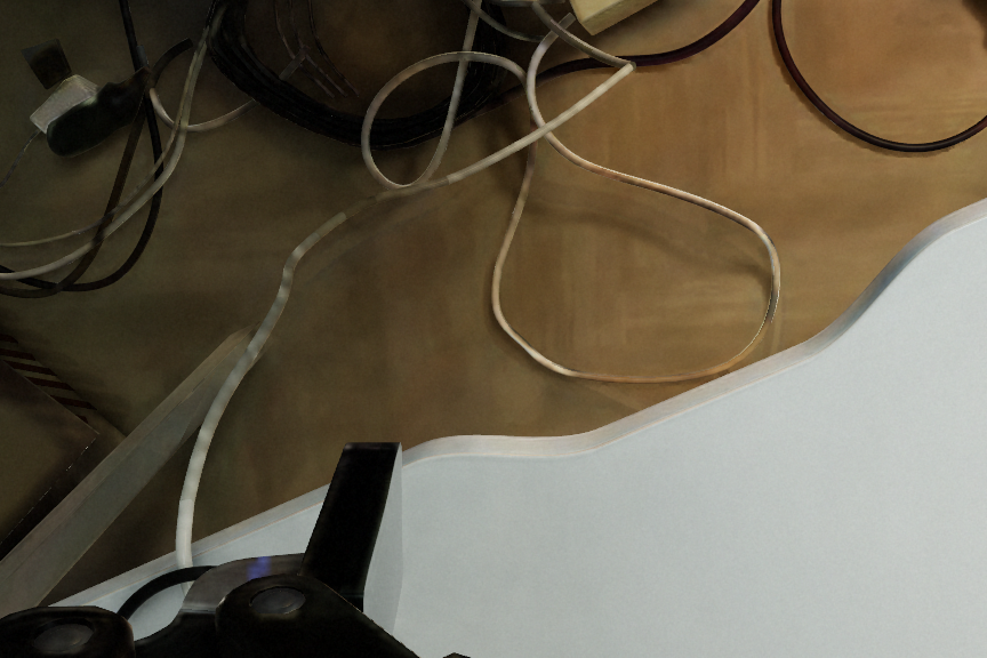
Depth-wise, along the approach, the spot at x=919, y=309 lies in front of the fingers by 13.1 in.
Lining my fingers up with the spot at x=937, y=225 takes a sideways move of 6.2 in right.
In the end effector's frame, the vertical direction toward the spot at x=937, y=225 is down.
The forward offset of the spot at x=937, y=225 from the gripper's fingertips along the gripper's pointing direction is 13.5 in.
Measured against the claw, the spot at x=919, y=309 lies right.
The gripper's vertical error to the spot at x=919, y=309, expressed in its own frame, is 3.1 in down.
